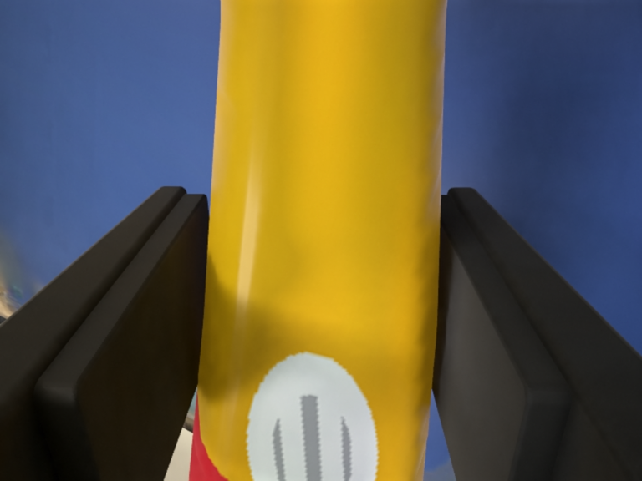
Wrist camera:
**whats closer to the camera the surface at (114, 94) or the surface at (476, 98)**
Closer: the surface at (476, 98)

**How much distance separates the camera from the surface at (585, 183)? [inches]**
Close to 4.5 inches.

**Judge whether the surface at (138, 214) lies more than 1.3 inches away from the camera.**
yes

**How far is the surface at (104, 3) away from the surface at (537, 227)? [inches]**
About 5.5 inches.

